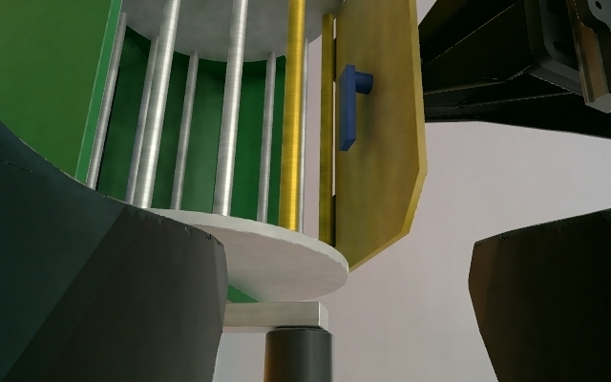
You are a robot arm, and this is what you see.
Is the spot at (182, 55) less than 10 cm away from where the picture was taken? No
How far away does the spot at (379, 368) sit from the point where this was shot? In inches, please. 20
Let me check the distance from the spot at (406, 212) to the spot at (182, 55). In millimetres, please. 203
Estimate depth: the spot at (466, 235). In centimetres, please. 55
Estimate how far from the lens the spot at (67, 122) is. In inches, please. 5
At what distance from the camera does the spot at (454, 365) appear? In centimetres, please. 49
